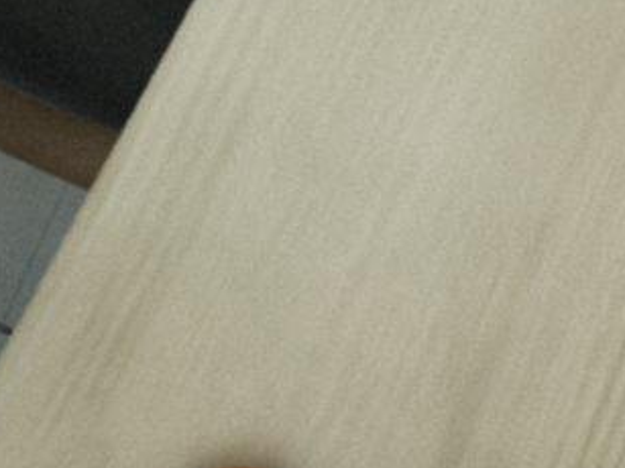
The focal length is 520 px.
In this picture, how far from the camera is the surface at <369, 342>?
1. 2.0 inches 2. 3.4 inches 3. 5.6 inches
3
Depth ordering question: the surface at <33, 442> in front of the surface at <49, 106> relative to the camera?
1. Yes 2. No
1
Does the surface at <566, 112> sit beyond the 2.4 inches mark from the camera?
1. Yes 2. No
1
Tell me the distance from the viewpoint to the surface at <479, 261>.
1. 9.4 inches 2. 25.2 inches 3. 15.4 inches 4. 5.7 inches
4
